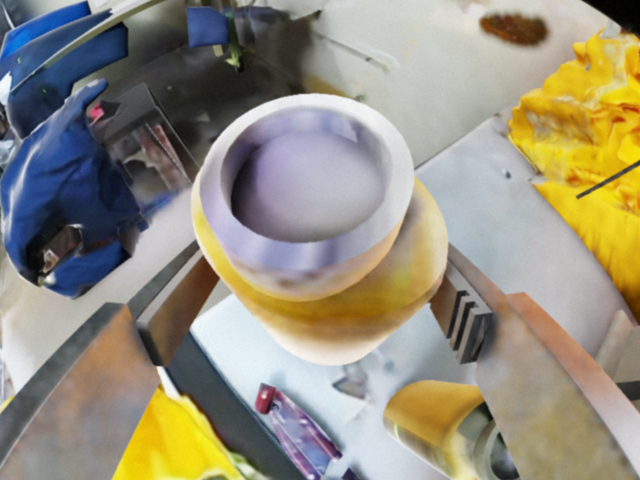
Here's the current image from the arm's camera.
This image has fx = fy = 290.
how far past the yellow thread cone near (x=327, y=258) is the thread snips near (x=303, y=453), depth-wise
11.4 cm

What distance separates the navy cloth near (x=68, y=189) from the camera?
62.6 cm

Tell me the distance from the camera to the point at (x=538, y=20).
38.4 cm

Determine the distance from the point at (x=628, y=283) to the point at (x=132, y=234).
144.4 cm

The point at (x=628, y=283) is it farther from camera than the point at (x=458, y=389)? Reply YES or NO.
YES

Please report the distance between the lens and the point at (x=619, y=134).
16.4 cm

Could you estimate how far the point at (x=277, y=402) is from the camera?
17.1 cm

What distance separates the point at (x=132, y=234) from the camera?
106.8 cm

